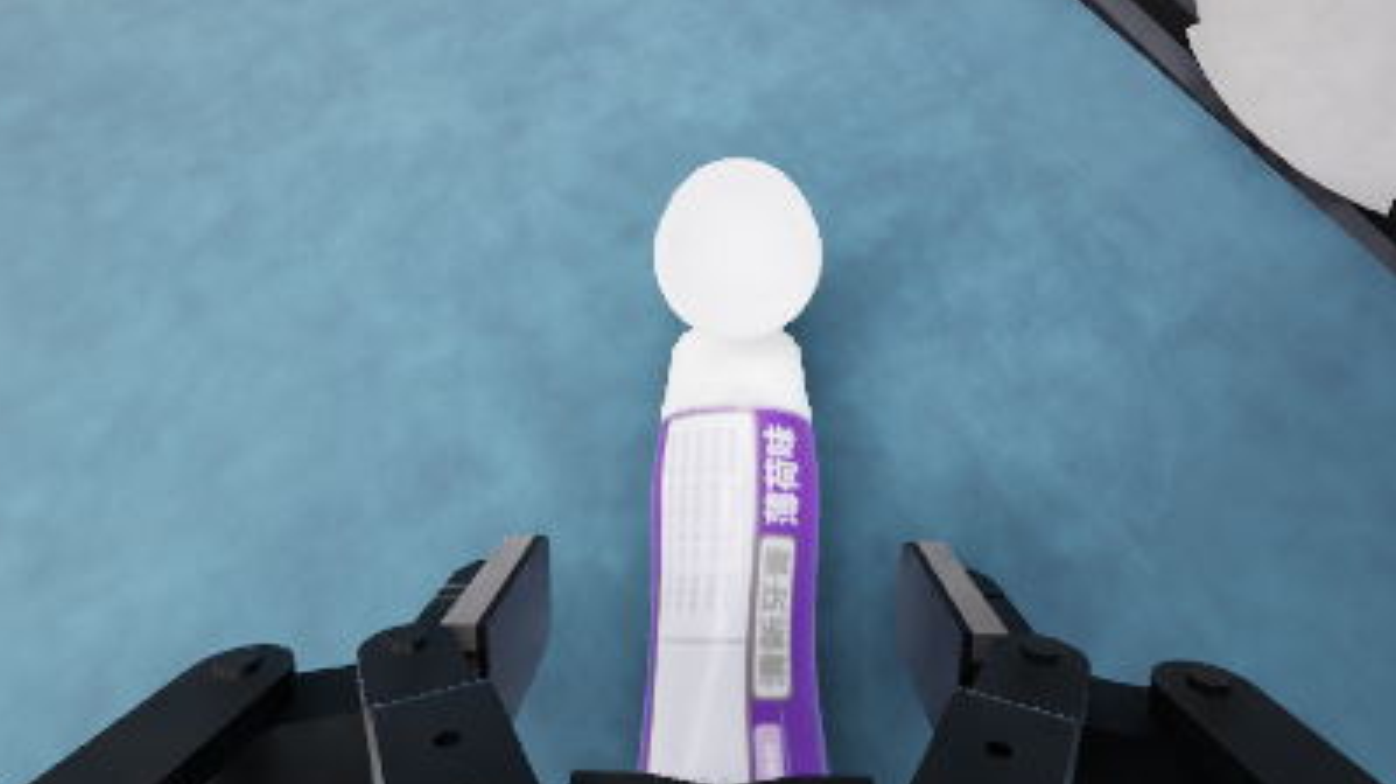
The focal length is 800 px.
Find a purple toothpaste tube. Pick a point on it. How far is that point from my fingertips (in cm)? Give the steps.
Where the fingertips would meet: pixel (724, 590), depth ~ 14.8 cm
Purple toothpaste tube: pixel (764, 701), depth ~ 14.5 cm
Ahead = object depth - fingertip depth = 14.5 - 14.8 = -0.3 cm
Right of the fingertips ~ 0.7 cm
Down from the fingertips ~ 2.0 cm
Distance = sqrt(ahead**2 + right**2 + down**2) = sqrt((-0.3)**2 + 0.7**2 + 2.0**2) = 2.1 cm
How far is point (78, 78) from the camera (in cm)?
23.4
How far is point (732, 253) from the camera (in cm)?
15.3
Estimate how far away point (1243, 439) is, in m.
0.196
